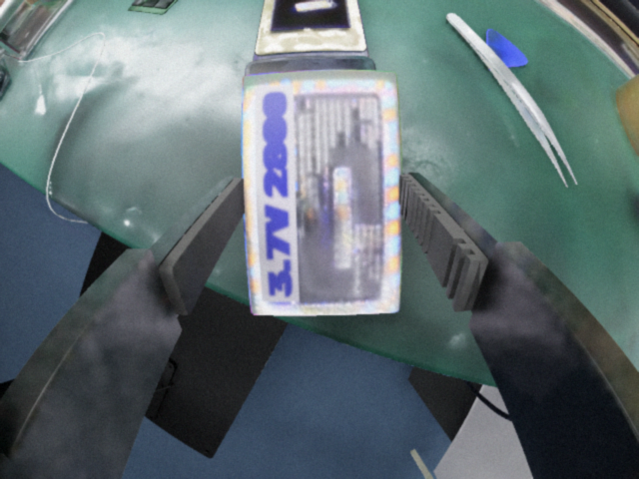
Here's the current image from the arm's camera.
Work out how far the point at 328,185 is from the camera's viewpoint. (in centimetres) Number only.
9.3
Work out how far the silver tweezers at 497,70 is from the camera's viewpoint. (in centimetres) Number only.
13.7
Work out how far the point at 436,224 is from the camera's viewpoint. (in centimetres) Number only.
6.1
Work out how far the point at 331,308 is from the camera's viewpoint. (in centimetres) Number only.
10.0
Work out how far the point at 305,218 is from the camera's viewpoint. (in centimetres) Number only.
9.5
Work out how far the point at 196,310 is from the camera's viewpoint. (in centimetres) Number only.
54.6
